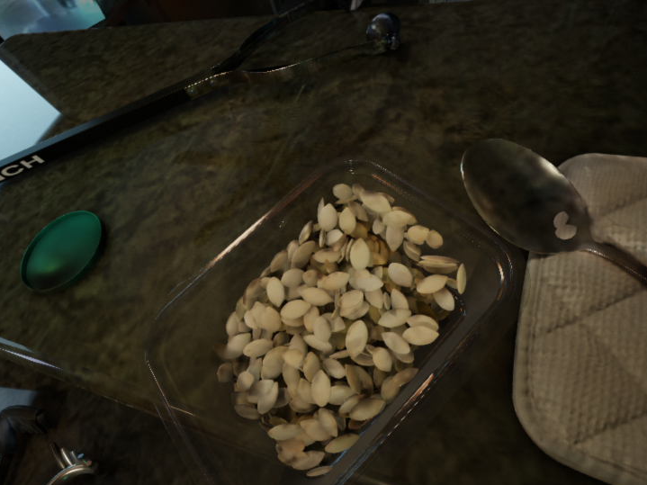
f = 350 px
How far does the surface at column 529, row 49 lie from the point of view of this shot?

around 0.326m

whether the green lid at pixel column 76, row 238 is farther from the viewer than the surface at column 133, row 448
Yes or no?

no

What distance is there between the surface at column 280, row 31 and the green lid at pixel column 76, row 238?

around 0.336m

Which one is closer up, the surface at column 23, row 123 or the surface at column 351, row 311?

the surface at column 351, row 311

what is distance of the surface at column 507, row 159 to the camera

around 0.241m

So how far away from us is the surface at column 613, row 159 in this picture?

around 0.241m

